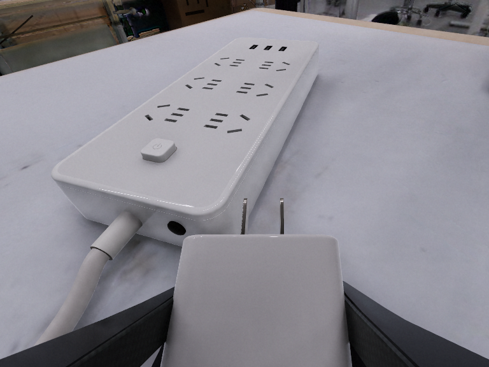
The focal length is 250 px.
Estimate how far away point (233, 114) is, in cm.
14.5
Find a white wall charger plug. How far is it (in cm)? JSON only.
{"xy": [276, 333], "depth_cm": 6.0}
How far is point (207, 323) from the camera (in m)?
0.062
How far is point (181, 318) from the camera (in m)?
0.063
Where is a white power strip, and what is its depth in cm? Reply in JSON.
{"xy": [144, 187], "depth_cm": 10.4}
